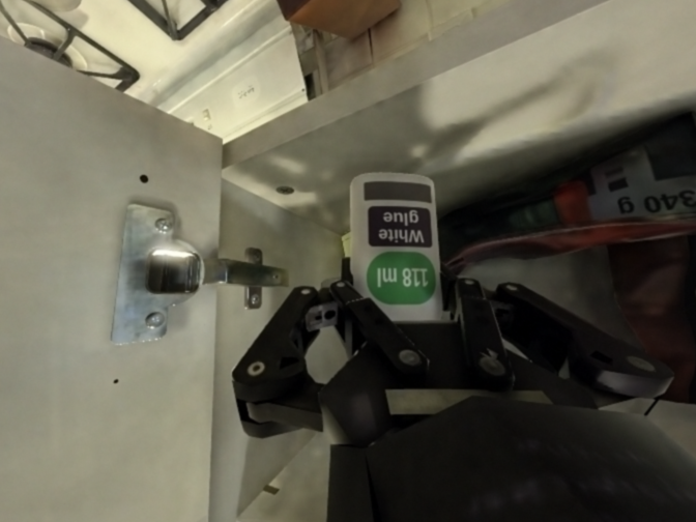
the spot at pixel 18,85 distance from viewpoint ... 8.4 cm
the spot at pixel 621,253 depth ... 23.5 cm
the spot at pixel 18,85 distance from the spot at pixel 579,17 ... 21.5 cm
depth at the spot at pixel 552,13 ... 8.4 cm
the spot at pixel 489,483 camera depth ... 3.5 cm
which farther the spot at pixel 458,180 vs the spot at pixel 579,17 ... The spot at pixel 458,180
